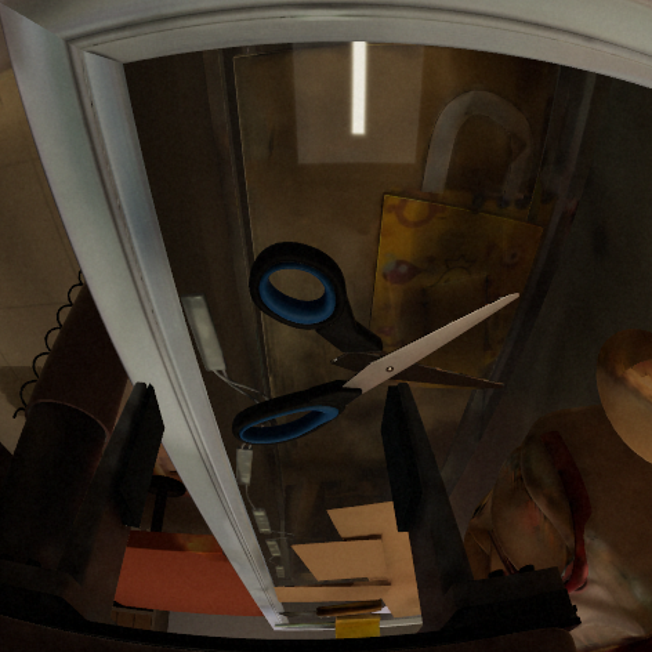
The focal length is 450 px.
The estimated depth of the flat tan rectangular sheet at pixel <322, 568> from the camera is 0.566m.
The estimated depth of the surface at <65, 645> from the camera is 0.060m.
The estimated depth of the surface at <543, 586> from the camera is 0.080m.
The estimated depth of the surface at <609, 478> from the camera is 0.272m.
The estimated depth of the surface at <513, 553> from the camera is 0.294m.
The estimated depth of the surface at <598, 423> from the camera is 0.306m.
The camera sees the surface at <50, 460> at a depth of 0.606m.
